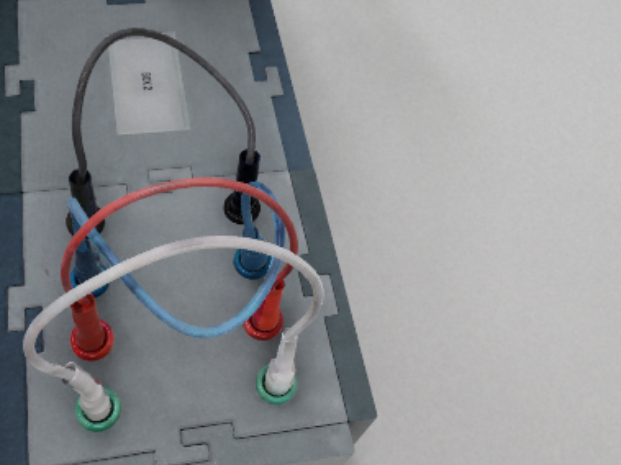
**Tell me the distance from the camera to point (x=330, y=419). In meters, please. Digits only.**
0.247

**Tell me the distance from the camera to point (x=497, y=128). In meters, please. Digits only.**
0.439

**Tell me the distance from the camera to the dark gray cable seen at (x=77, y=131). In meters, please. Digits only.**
0.211

